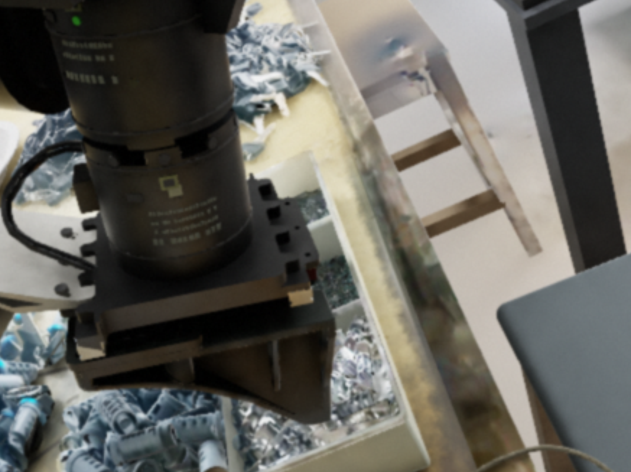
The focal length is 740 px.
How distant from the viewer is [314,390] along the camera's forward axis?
32.5 cm

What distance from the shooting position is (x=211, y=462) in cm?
33.9

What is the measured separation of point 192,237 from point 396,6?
1.227 m

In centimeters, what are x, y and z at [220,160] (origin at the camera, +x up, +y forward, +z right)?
(2.6, 25.5, -3.3)

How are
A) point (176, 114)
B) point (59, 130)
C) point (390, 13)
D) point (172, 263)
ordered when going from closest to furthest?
point (176, 114), point (172, 263), point (59, 130), point (390, 13)

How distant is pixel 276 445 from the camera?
1.189ft

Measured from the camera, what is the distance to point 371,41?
1.329m

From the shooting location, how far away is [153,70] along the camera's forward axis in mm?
226

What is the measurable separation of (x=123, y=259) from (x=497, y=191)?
126.3cm

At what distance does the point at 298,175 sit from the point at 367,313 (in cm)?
18.0

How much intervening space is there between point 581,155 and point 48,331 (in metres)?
0.590

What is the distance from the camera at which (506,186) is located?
145.4 cm

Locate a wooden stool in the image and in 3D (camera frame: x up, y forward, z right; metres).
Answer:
(419, 68), at (0.271, 1.211, 0.168)

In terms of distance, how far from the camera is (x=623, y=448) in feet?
2.078

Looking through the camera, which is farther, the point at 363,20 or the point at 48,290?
the point at 363,20

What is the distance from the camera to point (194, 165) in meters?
0.248

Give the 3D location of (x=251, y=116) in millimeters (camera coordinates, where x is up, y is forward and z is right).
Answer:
(113, 695, -60)

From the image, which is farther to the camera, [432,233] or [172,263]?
[432,233]
